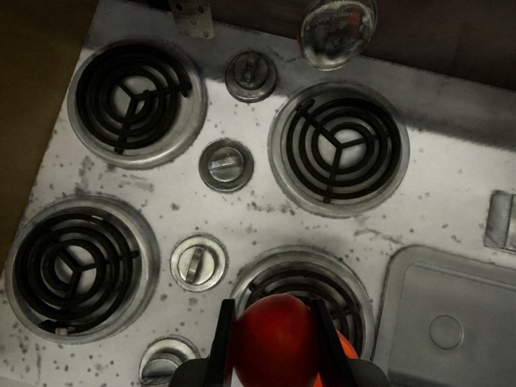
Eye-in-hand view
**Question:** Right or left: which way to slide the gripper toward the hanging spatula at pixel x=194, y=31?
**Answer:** Should be left.

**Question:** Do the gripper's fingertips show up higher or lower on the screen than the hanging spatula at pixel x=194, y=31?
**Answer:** The gripper's fingertips are lower in the 2D image.

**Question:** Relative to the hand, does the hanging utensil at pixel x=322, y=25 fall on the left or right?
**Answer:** Right.

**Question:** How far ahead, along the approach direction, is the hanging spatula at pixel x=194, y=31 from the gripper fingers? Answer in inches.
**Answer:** The hanging spatula at pixel x=194, y=31 is 3.6 in ahead.

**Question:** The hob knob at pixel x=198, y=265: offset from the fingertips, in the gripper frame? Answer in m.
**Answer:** Move 0.059 m to the left, 0.019 m down and 0.064 m forward.

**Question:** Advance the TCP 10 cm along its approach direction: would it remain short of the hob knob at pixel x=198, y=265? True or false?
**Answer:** false

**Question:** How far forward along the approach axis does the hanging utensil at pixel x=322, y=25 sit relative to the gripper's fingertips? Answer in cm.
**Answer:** 6.9 cm more.

